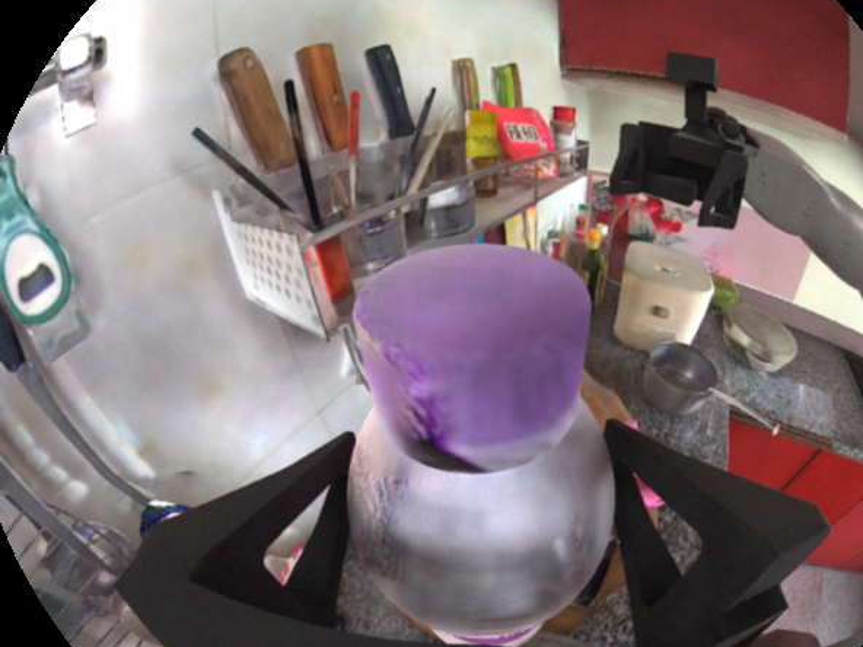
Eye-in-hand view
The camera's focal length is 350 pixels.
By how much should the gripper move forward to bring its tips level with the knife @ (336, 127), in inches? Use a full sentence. The remaining forward travel before the fingers are even with the knife @ (336, 127) is 8.7 in.
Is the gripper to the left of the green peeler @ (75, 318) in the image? No.
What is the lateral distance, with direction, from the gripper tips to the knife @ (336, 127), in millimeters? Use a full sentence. To be in line with the knife @ (336, 127), the fingertips should slide 127 mm to the left.
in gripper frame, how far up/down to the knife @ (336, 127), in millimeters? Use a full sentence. In the end effector's frame, the vertical correction needed to align with the knife @ (336, 127) is 141 mm up.
